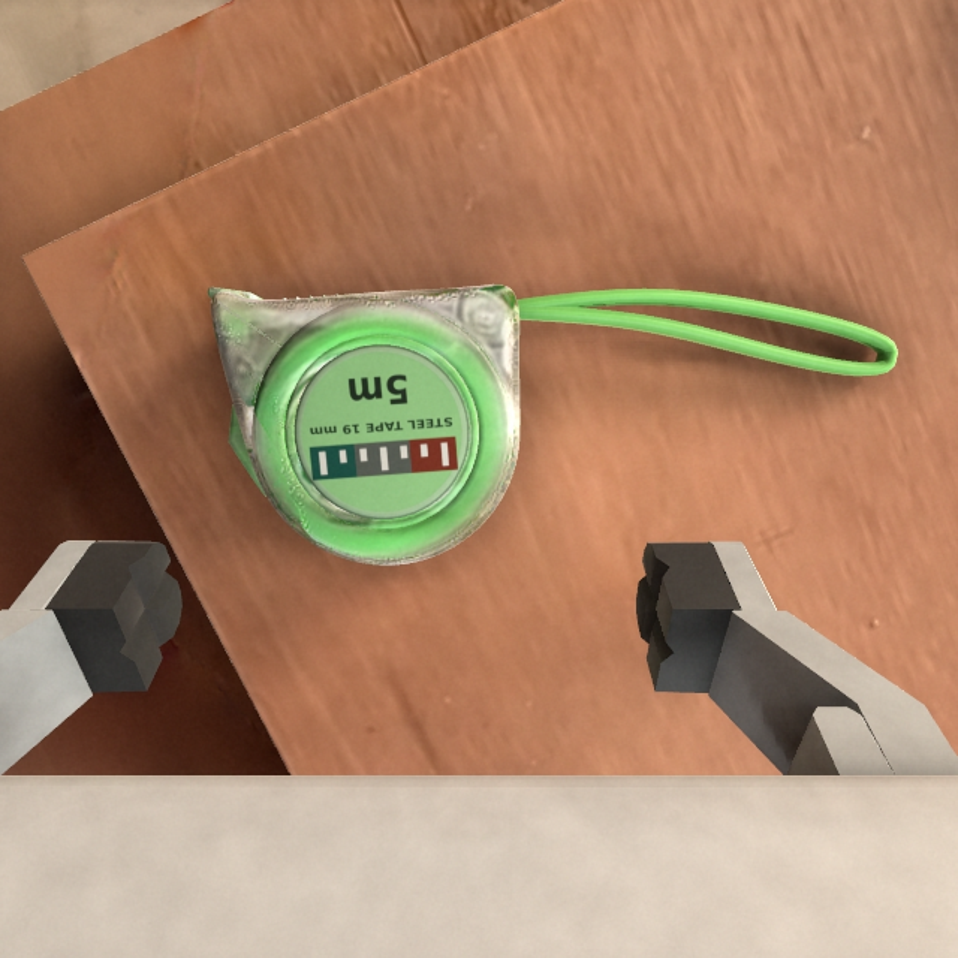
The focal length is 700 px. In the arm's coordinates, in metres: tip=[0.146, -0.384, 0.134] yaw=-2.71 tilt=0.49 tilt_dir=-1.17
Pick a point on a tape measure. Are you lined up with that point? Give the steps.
Tape measure: at (398, 437)
Going straight down, the gripper lands at: (423, 523)
Gap right in the picture ≈ -0.005 m
Gap up in the picture ≈ 0.020 m
Picture right, in the arm's axes = (cos(yaw), sin(yaw)) = (cos(-2.71), sin(-2.71)) = (-0.908, -0.418)
Picture up, in the arm's axes = (-sin(yaw), cos(yaw)) = (0.418, -0.908)
Move = gap right × picture right + gap up × picture up = -0.005 × (-0.908, -0.418) + 0.020 × (0.418, -0.908) = (0.013, -0.016) m
Target = tip + move = (0.146, -0.384) + (0.013, -0.016) = (0.159, -0.400) m
Length of the move = √(0.013² + (-0.016)²) = 0.021 m
Lined up (within 0.02 m)? 0.021 ≥ 0.02, so no
